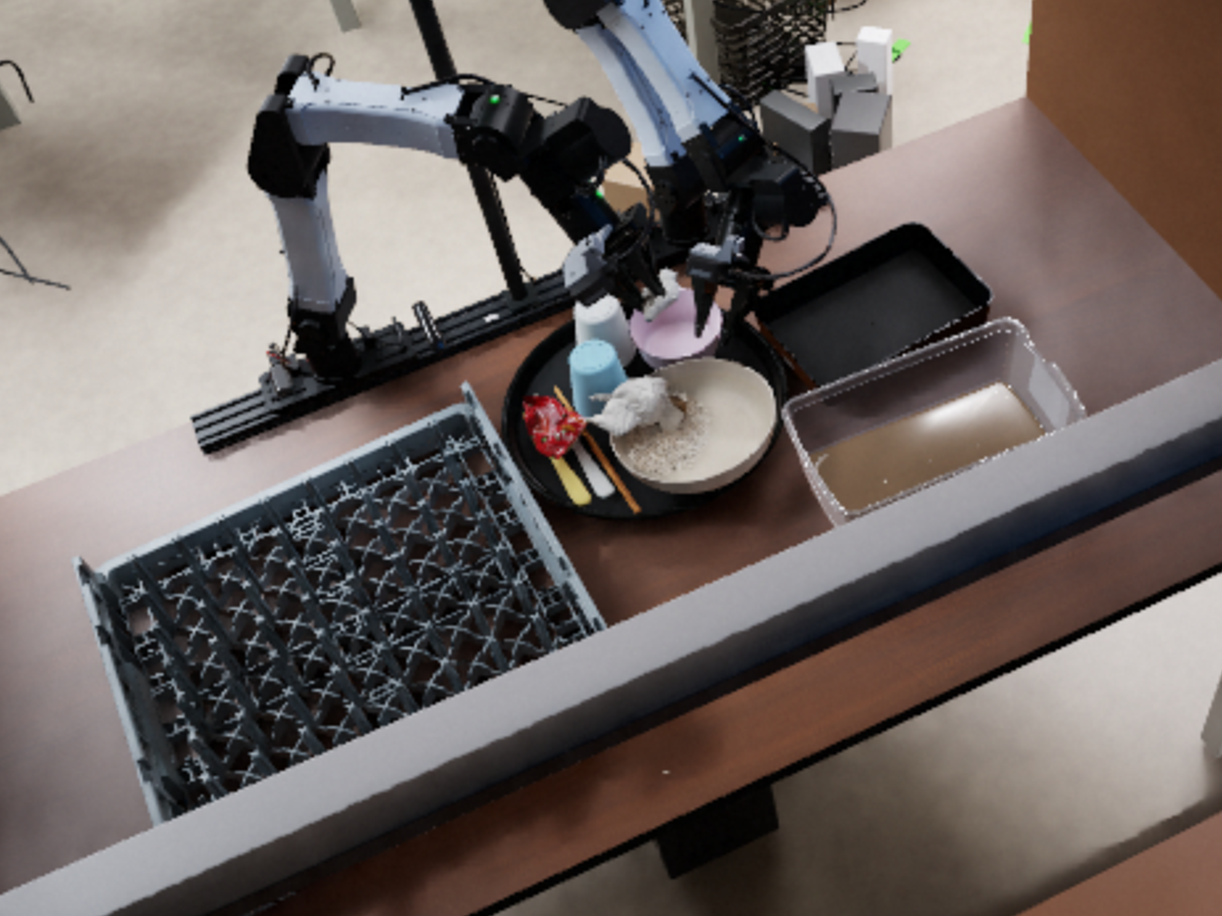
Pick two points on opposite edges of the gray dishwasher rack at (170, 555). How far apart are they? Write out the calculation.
Actual span ≈ 50.3 cm
Opposite edges: (113, 691), (538, 505)
Span in pixels = √((538 - 113)² + (691 - 505)²) = 464 px
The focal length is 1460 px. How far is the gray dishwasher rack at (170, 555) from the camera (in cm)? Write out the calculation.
Distance from the camera = focal length × actual span / span in pixels = 1460 × 50.3 / 464 = 158.3 cm
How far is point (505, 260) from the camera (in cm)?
188.3
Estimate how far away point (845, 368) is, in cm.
185.6
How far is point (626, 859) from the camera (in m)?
2.30
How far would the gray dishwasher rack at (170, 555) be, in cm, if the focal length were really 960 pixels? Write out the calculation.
Distance from the camera = focal length × actual span / span in pixels = 960 × 50.3 / 464 = 104.1 cm
